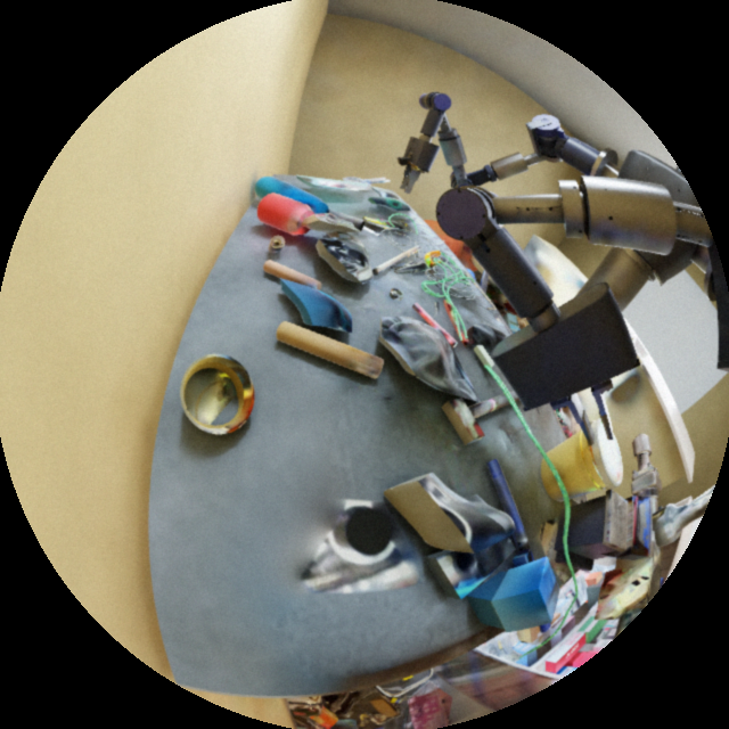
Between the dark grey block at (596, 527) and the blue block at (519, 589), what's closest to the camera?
blue block
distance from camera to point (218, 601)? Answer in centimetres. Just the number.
14.0
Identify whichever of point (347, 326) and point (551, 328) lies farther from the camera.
point (347, 326)
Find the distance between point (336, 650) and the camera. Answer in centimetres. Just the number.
13.5
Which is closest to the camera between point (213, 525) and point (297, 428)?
point (213, 525)
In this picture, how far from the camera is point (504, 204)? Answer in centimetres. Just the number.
20.0
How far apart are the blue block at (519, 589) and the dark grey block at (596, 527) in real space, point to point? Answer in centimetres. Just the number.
17.0
